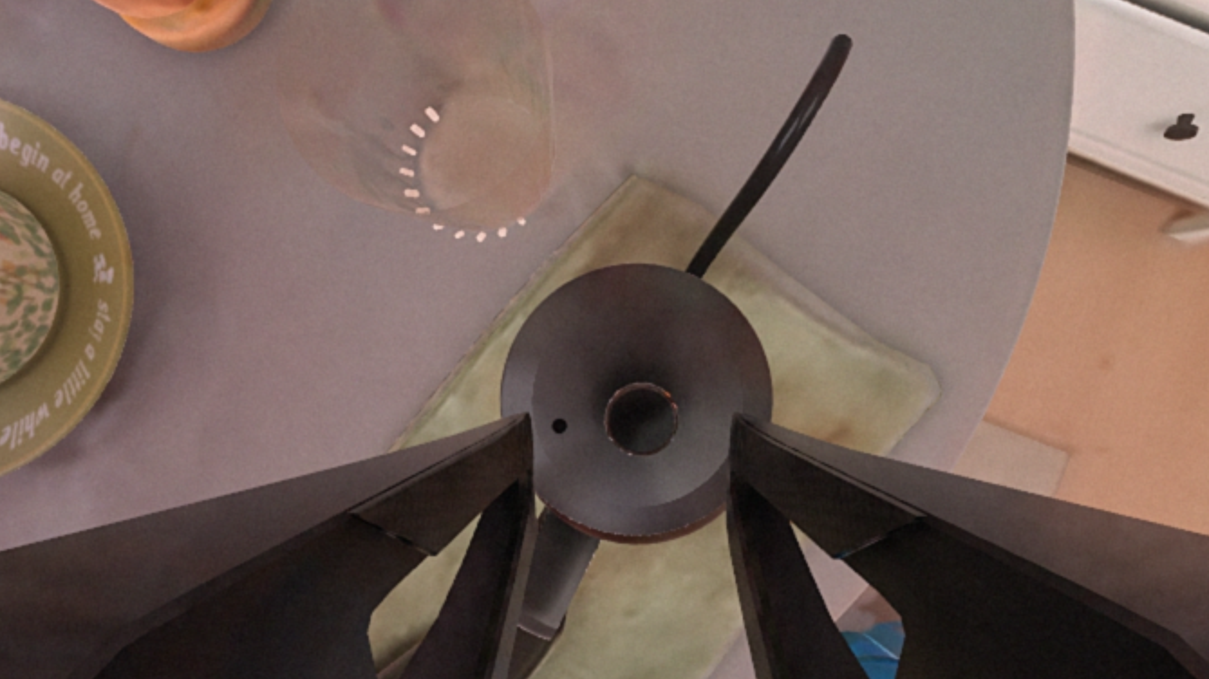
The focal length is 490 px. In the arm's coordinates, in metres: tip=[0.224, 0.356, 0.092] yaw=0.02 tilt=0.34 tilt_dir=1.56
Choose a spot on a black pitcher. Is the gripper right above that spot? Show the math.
Black pitcher: pixel (539, 614)
Where the gripper would land: (627, 433)
Offset right in the picture ≈ -0.024 m
Offset up in the picture ≈ -0.056 m
Picture right, in the arm's axes = (cos(yaw), sin(yaw)) = (cos(0.02), sin(0.02)) = (1.000, 0.020)
Picture up, in the arm's axes = (-sin(yaw), cos(yaw)) = (-0.020, 1.000)
Move = offset right × picture right + offset up × picture up = -0.024 × (1.000, 0.020) + (-0.056) × (-0.020, 1.000) = (-0.023, -0.056) m
New position = tip + move = (0.224, 0.356) + (-0.023, -0.056) = (0.201, 0.300) m
Length of the move = √((-0.023)² + (-0.056)²) = 0.061 m
Lined up (within 0.02 m)? 0.061 ≥ 0.02, so no
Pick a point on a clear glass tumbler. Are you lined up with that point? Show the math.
Clear glass tumbler: pixel (452, 111)
Where the gripper would land: (627, 433)
Offset right in the picture ≈ -0.080 m
Offset up in the picture ≈ 0.126 m
Picture right, in the arm's axes = (cos(yaw), sin(yaw)) = (cos(0.02), sin(0.02)) = (1.000, 0.020)
Picture up, in the arm's axes = (-sin(yaw), cos(yaw)) = (-0.020, 1.000)
Move = offset right × picture right + offset up × picture up = -0.080 × (1.000, 0.020) + 0.126 × (-0.020, 1.000) = (-0.083, 0.124) m
New position = tip + move = (0.224, 0.356) + (-0.083, 0.124) = (0.141, 0.480) m
Length of the move = √((-0.083)² + 0.124²) = 0.149 m
Lined up (within 0.02 m)? 0.149 ≥ 0.02, so no
